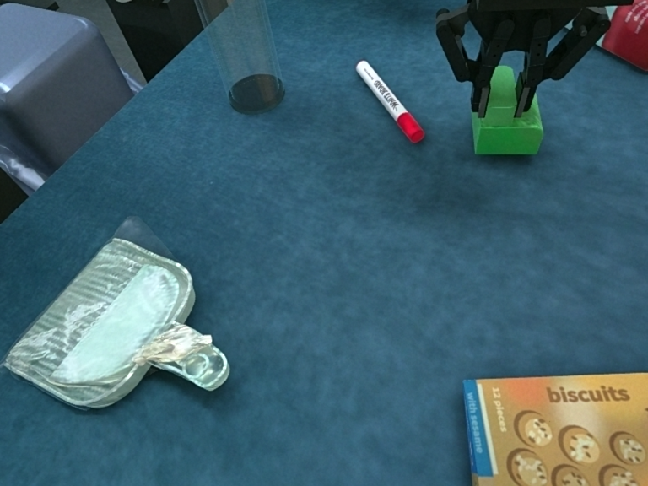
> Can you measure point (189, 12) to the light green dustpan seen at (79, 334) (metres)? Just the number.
0.616
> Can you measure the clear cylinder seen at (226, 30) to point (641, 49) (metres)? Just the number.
0.449
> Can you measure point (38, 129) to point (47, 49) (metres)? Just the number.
0.116
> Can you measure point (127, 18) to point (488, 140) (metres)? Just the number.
0.677
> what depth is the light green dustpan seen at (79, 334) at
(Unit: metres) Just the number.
0.405
